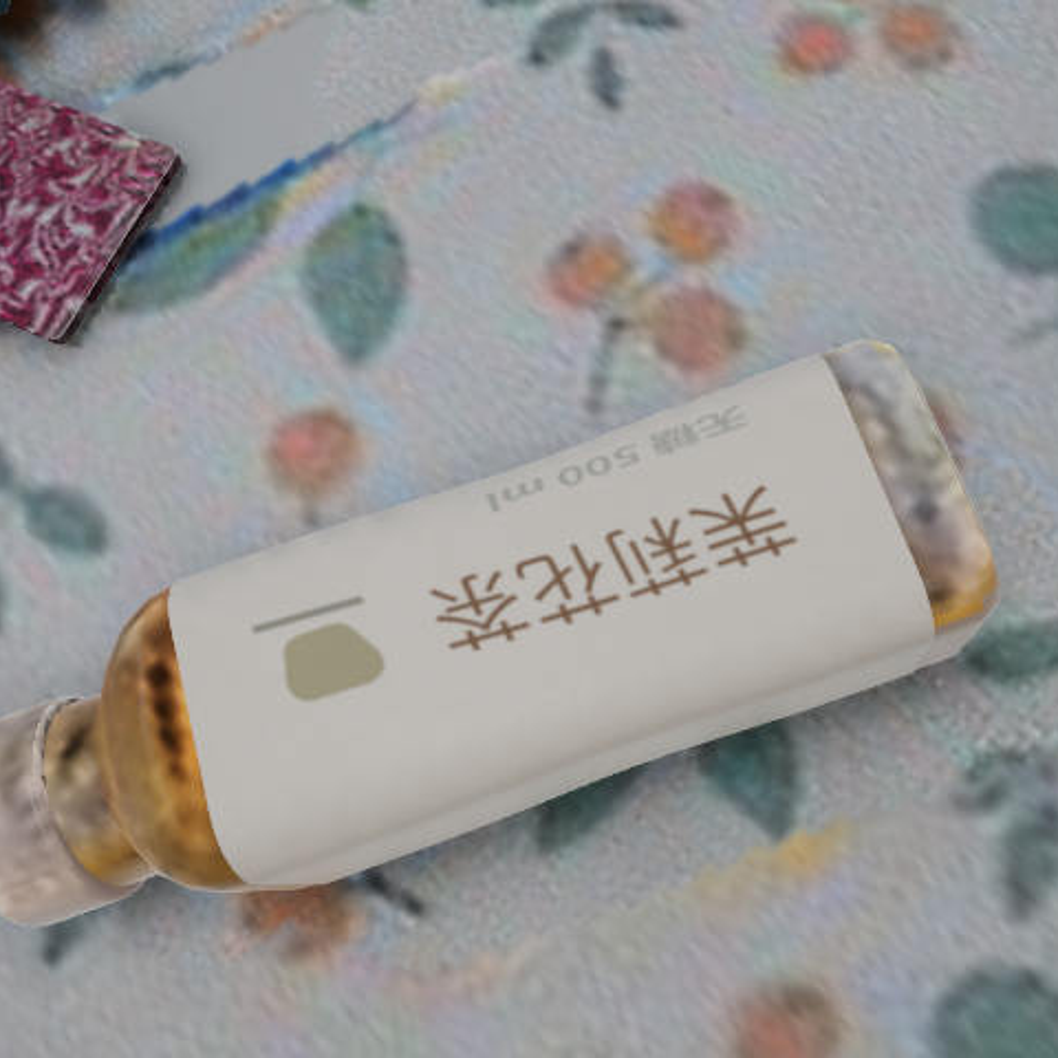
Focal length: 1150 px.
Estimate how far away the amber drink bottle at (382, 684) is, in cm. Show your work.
Physical size ≈ 16.9 cm
Endpoints: (50, 803), (962, 478)
Apparent size = √((962 - 50)² + (803 - 478)²) = 968 px
Distance from the camera = focal length × physical size / apparent size = 1150 × 16.9 / 968 = 20.1 cm
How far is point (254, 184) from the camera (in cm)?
28.8
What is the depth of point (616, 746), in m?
0.20
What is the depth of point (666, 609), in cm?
19.3
